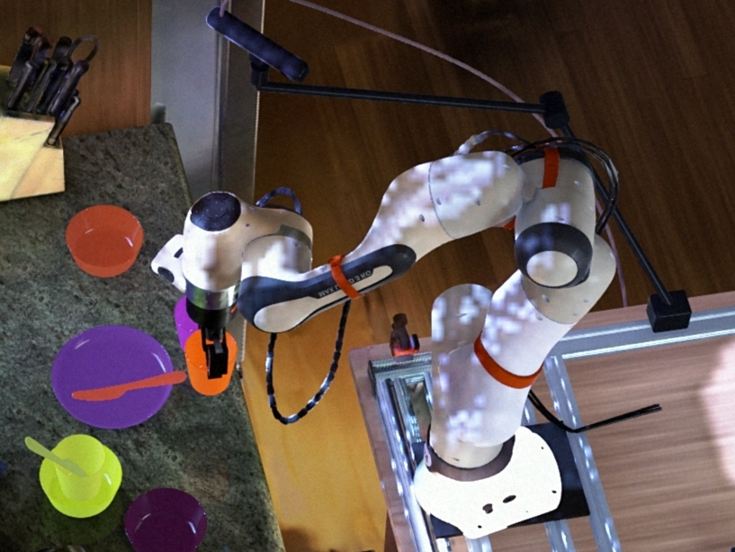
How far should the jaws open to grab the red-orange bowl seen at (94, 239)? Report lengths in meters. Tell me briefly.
Probably around 0.12 metres.
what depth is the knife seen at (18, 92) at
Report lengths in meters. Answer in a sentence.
The knife seen at (18, 92) sits about 4.63 metres away.
